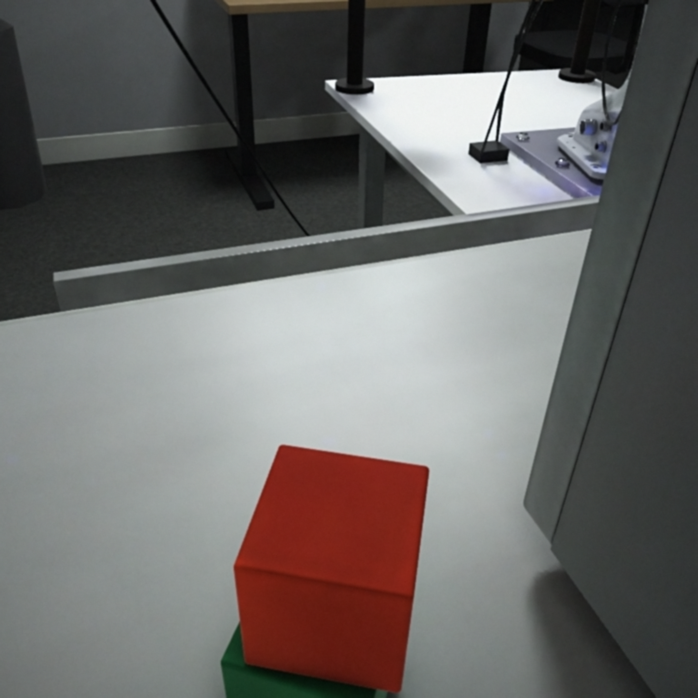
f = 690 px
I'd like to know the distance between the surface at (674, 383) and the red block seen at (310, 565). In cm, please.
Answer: 11.8
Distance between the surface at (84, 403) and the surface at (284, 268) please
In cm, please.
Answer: 33.1
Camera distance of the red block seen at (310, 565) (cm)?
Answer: 18.8
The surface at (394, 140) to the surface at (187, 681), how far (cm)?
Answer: 103.2
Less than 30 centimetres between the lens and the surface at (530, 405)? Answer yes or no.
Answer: no
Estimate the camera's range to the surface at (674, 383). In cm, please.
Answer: 20.3
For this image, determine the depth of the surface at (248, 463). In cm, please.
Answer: 35.5
